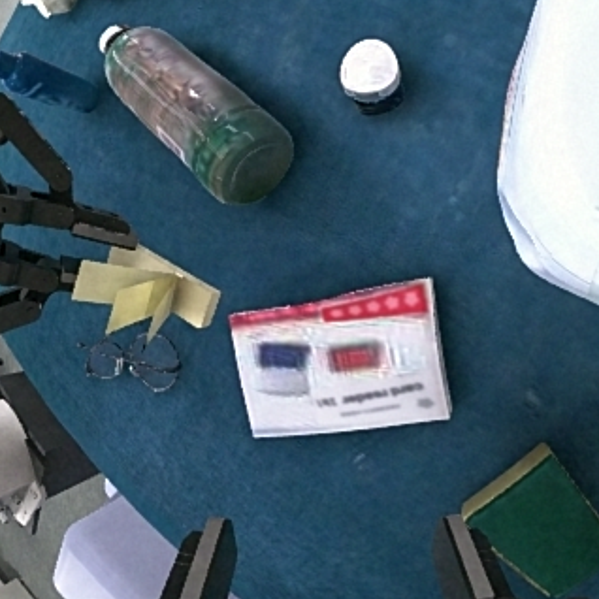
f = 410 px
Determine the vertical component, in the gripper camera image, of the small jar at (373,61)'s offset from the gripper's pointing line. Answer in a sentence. The TCP, moving up or down in the tool frame to center on the small jar at (373,61), needs to go 19.0 cm up.
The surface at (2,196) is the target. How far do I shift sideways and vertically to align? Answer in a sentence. To aim the arm at the surface at (2,196), jog it 14.6 cm to the left and 11.3 cm up.
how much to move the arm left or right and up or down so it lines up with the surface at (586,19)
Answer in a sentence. You point straight at the surface at (586,19) after moving 8.9 cm to the right and 17.5 cm up.
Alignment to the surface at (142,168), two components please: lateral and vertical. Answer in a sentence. To line the gripper up with the surface at (142,168), it should move 16.2 cm to the left and 13.4 cm up.
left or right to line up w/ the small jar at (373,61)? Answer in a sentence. To line up with the small jar at (373,61), the gripper must shift right.
